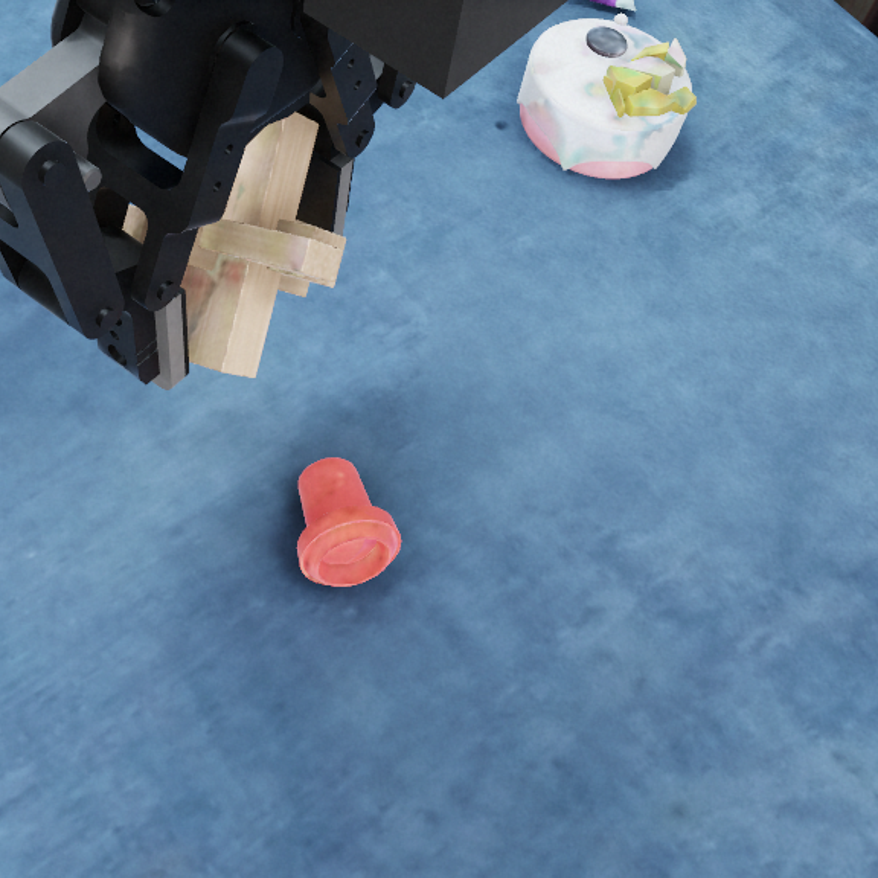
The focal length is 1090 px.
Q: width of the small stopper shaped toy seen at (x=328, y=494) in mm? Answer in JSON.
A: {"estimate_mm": 28}
